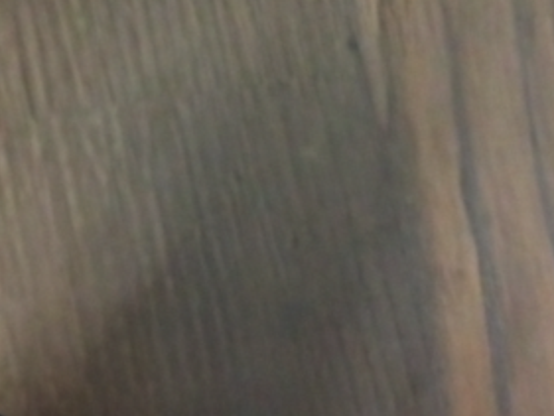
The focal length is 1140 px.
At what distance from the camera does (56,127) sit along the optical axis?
0.632 feet

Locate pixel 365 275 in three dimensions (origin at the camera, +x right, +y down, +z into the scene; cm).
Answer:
(1.8, 1.4, 23.3)

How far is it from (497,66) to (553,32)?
2.4cm

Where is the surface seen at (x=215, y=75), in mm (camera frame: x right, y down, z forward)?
(-11, -25, 213)

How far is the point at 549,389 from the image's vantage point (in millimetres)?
265

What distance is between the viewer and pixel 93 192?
19.6 centimetres

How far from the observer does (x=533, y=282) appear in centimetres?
26.4

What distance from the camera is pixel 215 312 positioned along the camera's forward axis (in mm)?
210

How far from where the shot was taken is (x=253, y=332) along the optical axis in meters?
0.215

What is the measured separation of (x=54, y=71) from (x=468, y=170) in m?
0.101

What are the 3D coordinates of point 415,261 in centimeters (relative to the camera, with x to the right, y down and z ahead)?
(2.9, 1.1, 24.1)

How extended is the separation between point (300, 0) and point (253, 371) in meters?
0.073

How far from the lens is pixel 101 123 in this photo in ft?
0.649

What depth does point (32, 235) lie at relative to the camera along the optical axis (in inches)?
7.43

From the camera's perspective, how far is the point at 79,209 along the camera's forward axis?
19.4 cm
